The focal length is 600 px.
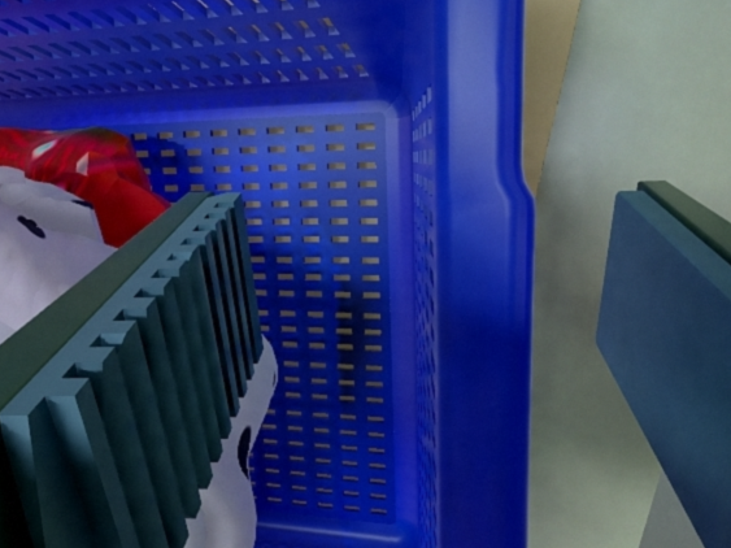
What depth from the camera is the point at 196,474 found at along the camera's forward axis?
0.205 ft

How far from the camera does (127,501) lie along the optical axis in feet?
0.157

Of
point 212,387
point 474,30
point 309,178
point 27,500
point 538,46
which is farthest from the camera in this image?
point 309,178

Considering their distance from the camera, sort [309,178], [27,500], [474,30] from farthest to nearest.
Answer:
[309,178]
[474,30]
[27,500]

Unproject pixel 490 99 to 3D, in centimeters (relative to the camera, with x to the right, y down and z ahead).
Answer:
(2.4, -3.3, 11.6)

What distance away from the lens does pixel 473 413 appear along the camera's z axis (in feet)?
0.425

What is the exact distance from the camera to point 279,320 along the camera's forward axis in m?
0.251

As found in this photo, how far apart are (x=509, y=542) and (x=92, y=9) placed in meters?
0.173

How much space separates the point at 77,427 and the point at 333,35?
162 mm

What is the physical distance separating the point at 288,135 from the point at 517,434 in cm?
15.2

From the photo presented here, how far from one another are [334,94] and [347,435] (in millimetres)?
138

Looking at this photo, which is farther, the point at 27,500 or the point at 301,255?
the point at 301,255

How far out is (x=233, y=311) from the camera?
0.074 meters

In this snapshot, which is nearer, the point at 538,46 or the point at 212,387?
the point at 212,387

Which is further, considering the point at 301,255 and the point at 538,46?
the point at 301,255

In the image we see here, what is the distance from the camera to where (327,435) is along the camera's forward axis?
0.256 meters

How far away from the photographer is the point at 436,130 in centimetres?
12.3

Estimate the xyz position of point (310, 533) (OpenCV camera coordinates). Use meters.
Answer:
(-0.024, 0.115, 0.266)

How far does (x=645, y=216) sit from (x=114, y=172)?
0.585 feet

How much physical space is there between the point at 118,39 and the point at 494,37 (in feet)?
0.429

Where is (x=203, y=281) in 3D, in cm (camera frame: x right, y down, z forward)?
(-1.7, 0.1, 6.4)

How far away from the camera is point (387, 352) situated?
242mm

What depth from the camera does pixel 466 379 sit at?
0.422ft
